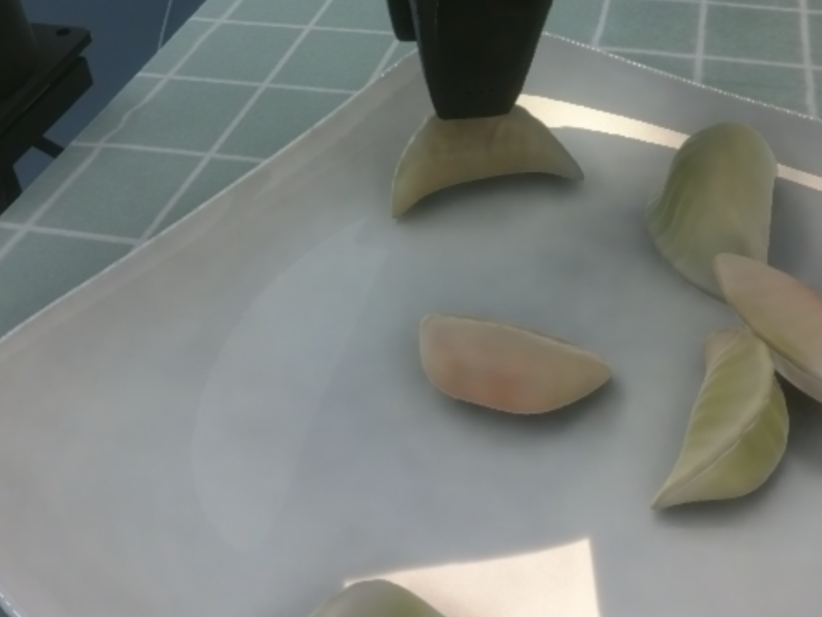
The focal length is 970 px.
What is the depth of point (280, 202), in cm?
28.3
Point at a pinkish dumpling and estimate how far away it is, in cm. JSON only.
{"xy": [791, 318], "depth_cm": 21.4}
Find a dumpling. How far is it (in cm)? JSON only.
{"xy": [434, 166], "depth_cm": 28.1}
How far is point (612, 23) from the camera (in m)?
0.387
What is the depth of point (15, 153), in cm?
31.9
